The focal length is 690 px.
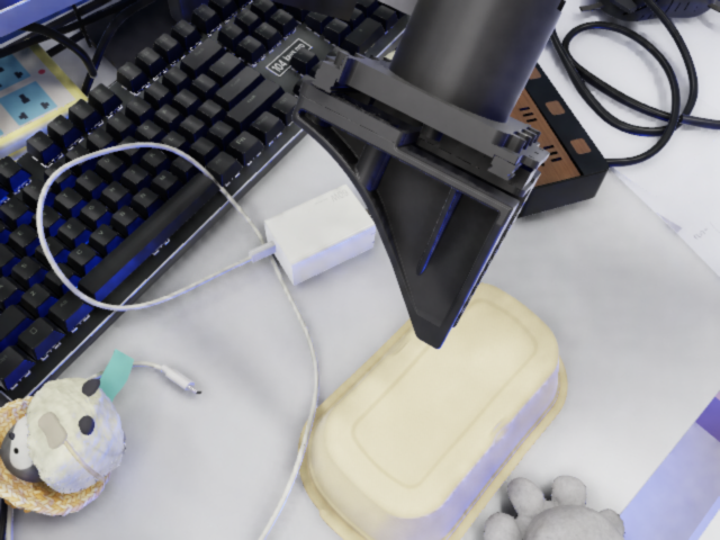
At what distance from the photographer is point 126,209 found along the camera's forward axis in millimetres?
465

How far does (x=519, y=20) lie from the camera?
0.265 metres

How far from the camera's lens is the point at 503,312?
0.426m

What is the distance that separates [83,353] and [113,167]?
130 mm

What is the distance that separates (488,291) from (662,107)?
0.281m

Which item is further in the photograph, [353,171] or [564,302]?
[564,302]

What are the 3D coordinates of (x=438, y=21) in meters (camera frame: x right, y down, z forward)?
(0.031, -0.098, 0.271)

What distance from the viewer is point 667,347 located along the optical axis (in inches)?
18.62

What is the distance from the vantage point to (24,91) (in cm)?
52.3

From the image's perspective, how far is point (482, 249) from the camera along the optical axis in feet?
0.916

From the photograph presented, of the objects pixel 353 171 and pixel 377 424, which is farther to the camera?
pixel 377 424

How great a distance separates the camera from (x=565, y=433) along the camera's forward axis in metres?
0.438

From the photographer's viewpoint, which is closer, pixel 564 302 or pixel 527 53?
pixel 527 53

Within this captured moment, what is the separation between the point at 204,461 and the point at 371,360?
0.123 metres

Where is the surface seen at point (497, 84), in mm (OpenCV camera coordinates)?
(55, -74, 276)

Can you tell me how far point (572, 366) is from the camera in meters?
0.462

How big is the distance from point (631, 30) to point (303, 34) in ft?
0.967
